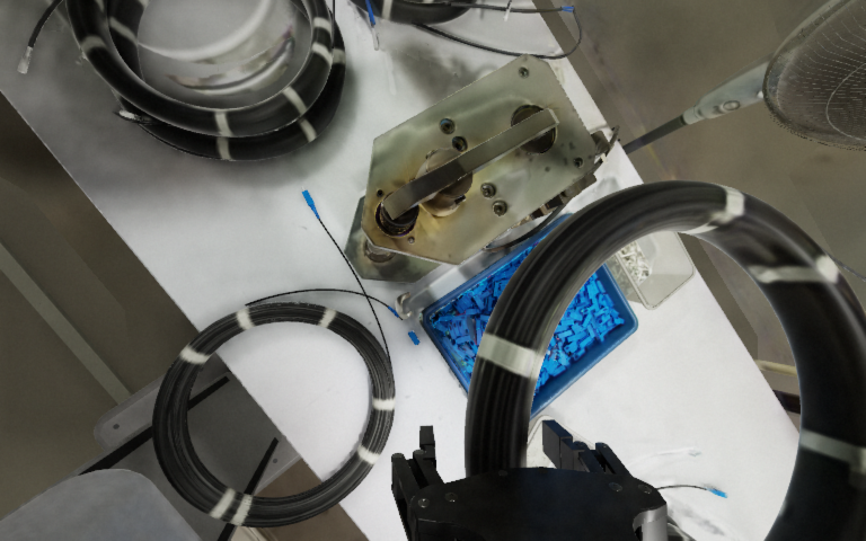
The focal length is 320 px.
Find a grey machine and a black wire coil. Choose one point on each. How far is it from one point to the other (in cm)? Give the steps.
Grey machine: pixel (461, 165), depth ≈ 24.1 cm
Black wire coil: pixel (240, 505), depth ≈ 41.0 cm
Difference across the image ≈ 47.1 cm
Depth difference = 41.0 − 24.1 = 16.9 cm
Total distance = √(difference across the image² + depth difference²) = √(47.1² + 16.9²) = 50.0 cm
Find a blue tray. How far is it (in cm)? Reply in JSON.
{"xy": [608, 340], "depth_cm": 54.2}
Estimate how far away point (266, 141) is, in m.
0.430
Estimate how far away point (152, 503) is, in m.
0.218
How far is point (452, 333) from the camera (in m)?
0.501
